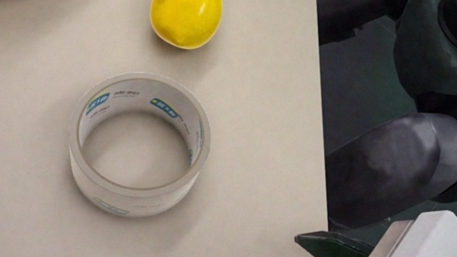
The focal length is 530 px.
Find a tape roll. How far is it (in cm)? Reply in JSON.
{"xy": [156, 95], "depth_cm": 36.1}
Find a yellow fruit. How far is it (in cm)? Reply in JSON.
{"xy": [183, 19], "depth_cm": 37.4}
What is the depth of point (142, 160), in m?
0.371
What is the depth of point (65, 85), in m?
0.380
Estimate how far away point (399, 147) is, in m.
0.563
